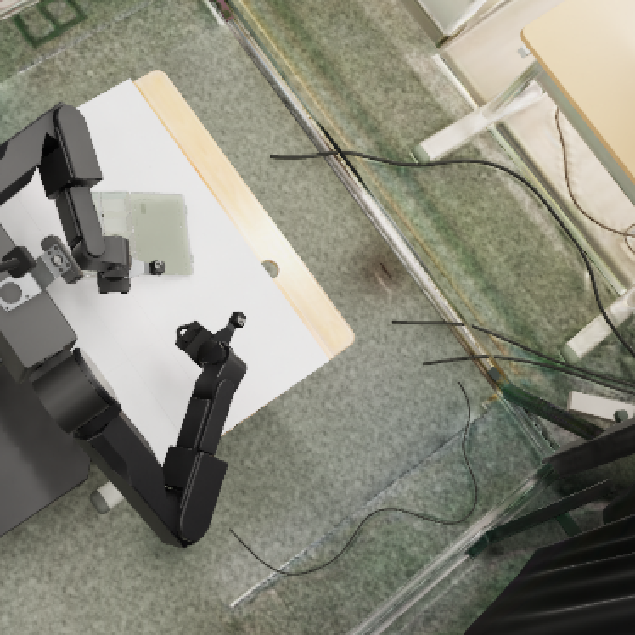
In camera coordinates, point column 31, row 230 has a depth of 2.76 m.
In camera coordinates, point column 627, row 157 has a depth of 3.15 m.
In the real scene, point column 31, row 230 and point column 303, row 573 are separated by 1.21 m, point to point.
